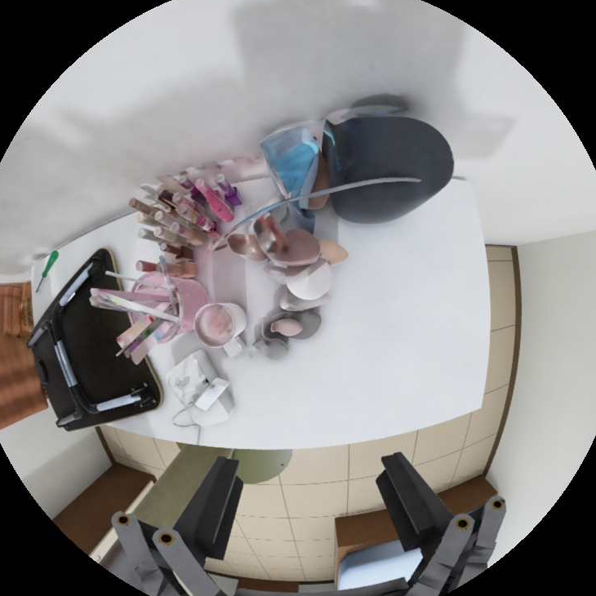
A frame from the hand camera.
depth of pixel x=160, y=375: 33.5 cm
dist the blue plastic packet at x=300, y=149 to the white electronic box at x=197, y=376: 32.5 cm
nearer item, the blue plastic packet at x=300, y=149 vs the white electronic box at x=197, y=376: The blue plastic packet
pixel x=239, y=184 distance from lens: 32.3 cm
